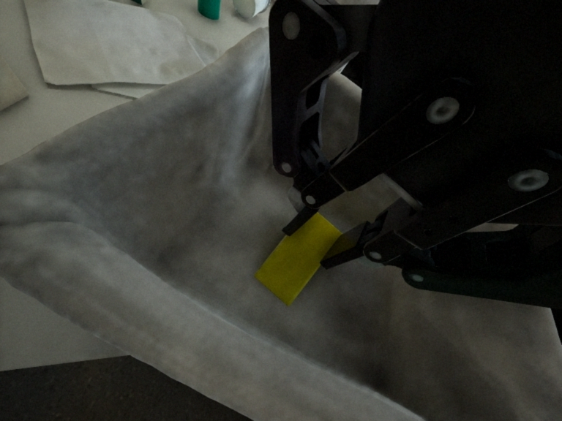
Work out how much farther the yellow block at pixel (288, 278) lies from the camera than the point at (358, 157) does. Answer in cm. -> 6.0 centimetres.
depth of the point at (264, 245)
Answer in cm. -> 13.7 centimetres.
Tell me the distance from the camera to the point at (186, 24). Answer in cm. -> 24.3 centimetres.
The yellow block at pixel (288, 278) and the point at (186, 24): distance in cm? -> 31.9 centimetres.
